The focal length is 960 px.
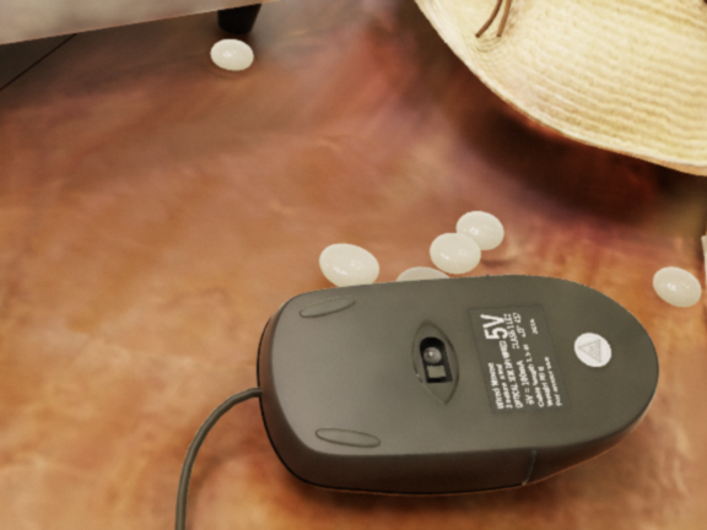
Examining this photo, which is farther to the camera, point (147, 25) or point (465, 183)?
point (147, 25)

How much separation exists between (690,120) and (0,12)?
254 millimetres

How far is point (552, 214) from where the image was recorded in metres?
0.366

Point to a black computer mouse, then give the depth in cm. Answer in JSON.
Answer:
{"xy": [350, 417], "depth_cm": 23.7}

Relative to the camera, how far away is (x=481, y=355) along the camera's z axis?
0.827ft

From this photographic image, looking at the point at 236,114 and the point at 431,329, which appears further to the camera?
the point at 236,114

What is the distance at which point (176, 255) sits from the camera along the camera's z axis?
304mm

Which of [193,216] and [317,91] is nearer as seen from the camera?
[193,216]

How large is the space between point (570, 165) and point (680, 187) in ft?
0.160

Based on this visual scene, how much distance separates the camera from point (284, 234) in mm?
323

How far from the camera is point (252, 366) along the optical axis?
0.276 metres

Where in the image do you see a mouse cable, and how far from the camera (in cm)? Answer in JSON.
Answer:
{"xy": [208, 422], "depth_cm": 24.2}

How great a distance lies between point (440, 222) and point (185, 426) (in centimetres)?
13.2

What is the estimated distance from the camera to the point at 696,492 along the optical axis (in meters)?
0.276

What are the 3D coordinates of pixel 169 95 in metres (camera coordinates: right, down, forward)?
(-0.071, -0.065, 0.371)

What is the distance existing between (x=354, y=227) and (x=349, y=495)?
11.1 centimetres

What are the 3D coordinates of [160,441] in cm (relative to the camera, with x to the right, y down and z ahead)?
(-5.0, 4.6, 25.0)

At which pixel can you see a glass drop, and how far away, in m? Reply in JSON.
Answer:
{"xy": [243, 54], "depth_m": 0.391}

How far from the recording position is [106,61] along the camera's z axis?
379 mm

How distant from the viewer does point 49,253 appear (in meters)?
0.293
